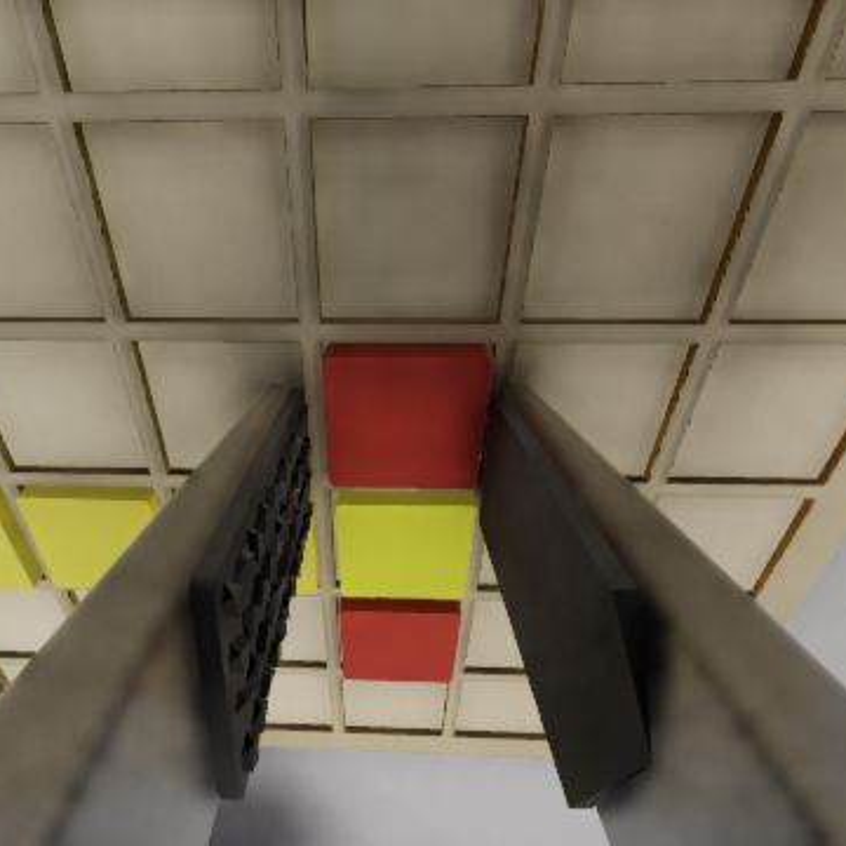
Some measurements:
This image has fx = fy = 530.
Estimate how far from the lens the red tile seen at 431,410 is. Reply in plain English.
Maybe 8.3 centimetres.

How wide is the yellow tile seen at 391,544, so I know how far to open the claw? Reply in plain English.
Roughly 2.5 centimetres.

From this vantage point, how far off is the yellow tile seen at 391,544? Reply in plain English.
I'd say 10.0 centimetres.

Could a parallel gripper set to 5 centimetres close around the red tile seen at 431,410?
Yes

